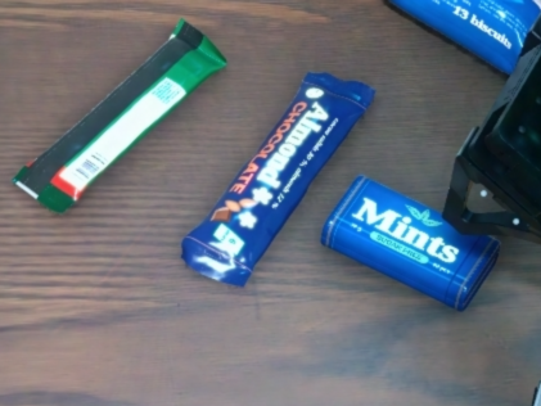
A gripper closing on the dark blue chocolate bar needs an opening of about 3 centimetres.
